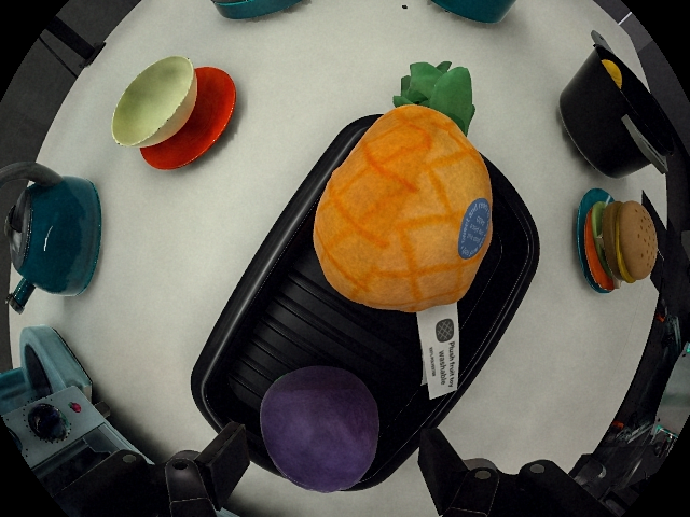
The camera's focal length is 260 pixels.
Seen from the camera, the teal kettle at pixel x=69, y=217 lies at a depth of 0.130 metres.
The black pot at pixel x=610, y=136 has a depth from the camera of 0.113 metres.
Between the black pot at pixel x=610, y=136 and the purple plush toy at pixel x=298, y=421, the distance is 0.285 metres.
